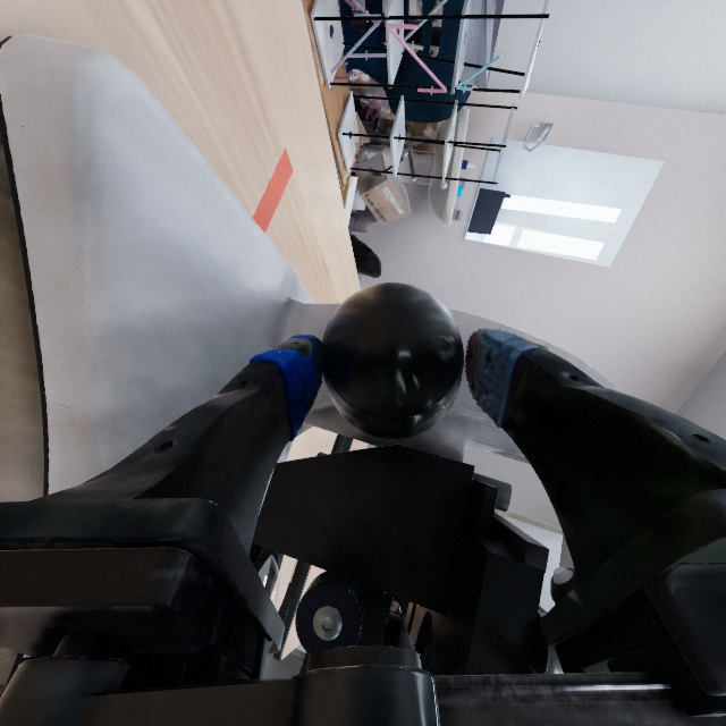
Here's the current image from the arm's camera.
Tell me the distance from the viewpoint to pixel (252, 259). In meters, please. Tell me briefly.
Answer:
The photo places pixel (252, 259) at a depth of 0.14 m.
Which would the camera see as farther away: pixel (77, 326) or pixel (408, 669)? Answer in a sentence.
Answer:
From the camera's viewpoint, the farther of pixel (77, 326) and pixel (408, 669) is pixel (77, 326).
Would pixel (213, 377) be more than 0.1 m from the camera in this shot? Reply YES or NO.
Answer:
YES
